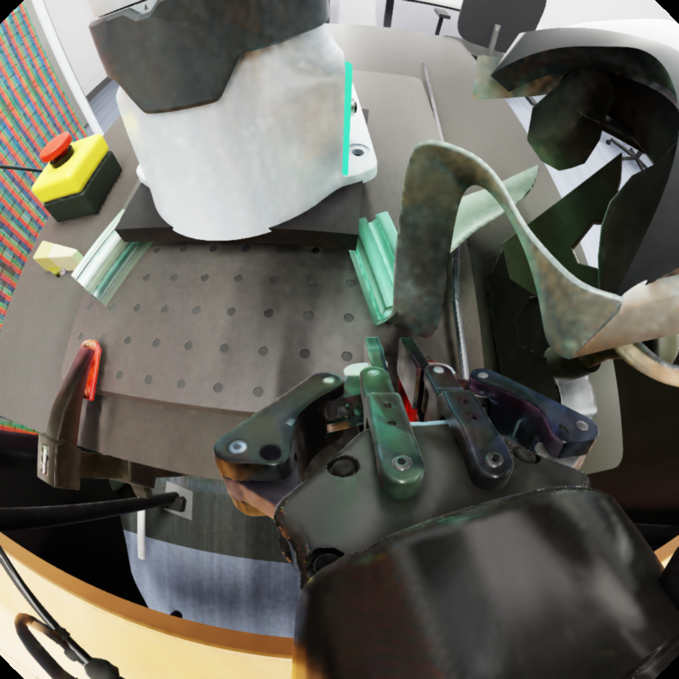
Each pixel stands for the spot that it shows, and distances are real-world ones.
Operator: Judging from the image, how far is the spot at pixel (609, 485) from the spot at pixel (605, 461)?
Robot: 58.1 centimeters
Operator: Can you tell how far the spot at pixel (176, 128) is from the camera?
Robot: 11.2 centimeters
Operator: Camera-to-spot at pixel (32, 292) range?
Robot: 21.9 centimeters
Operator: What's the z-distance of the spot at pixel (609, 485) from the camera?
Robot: 50.2 centimeters
